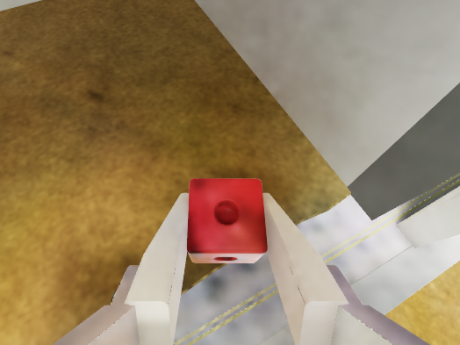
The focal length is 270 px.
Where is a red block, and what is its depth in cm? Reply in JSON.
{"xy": [236, 231], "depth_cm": 11.3}
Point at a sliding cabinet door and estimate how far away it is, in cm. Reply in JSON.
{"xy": [430, 223], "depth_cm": 13.7}
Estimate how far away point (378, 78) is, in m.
0.119
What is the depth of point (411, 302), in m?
0.353
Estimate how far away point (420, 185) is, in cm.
12.2
